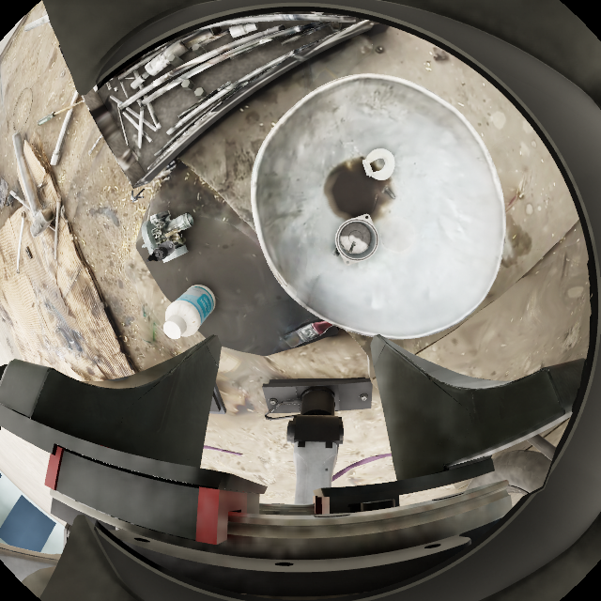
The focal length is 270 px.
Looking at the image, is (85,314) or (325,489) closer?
(325,489)

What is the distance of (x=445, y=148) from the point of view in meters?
0.259

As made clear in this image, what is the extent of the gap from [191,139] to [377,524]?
40.5 cm

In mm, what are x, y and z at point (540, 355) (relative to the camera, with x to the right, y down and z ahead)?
(508, 116, 413)

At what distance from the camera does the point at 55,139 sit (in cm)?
35.3

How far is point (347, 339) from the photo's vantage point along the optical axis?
0.464 m

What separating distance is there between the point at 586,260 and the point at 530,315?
0.187 m

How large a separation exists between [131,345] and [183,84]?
1.813 feet

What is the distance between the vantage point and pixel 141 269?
0.476 meters

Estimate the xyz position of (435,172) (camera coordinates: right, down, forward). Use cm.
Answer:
(17.2, -16.4, 29.4)

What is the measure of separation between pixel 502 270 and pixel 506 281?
0.021 m

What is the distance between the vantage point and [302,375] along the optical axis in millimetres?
514

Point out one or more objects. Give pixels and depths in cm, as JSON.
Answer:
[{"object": "black tool tray", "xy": [220, 72], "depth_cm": 27.1}, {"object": "round metal basin", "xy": [433, 141], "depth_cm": 26.3}, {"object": "metal sledge hammer", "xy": [37, 231], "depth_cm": 40.6}]

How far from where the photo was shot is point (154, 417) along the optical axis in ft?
0.250

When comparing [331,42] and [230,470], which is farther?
[230,470]

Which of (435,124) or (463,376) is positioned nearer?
(463,376)

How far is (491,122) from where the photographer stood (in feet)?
0.869

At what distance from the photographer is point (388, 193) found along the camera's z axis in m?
0.327
